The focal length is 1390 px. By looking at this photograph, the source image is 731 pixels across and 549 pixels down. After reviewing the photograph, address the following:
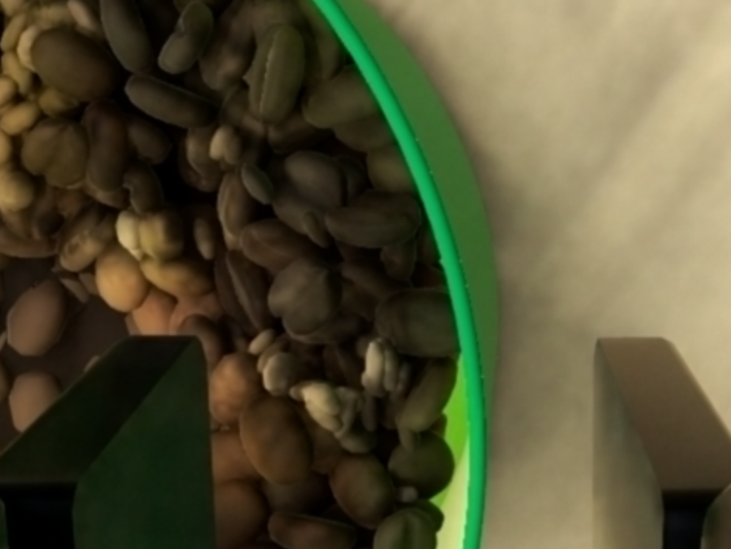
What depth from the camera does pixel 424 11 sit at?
0.159 m

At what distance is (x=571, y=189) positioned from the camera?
0.157m

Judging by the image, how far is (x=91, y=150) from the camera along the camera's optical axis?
0.153 m

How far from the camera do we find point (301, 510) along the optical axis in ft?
0.502

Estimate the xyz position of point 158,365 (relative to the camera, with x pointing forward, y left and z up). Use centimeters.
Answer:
(10.3, 1.5, -0.7)

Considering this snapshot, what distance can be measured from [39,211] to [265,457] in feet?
0.129

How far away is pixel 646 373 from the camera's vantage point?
0.324ft

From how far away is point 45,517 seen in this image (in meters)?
0.078

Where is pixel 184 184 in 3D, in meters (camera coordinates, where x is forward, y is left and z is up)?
(0.162, 0.021, 0.010)

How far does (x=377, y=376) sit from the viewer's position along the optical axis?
0.483 ft

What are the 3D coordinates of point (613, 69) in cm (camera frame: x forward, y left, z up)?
(15.2, -2.8, 2.3)

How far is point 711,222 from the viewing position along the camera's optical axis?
0.499ft

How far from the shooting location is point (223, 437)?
0.154 m

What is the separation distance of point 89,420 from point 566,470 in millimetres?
86
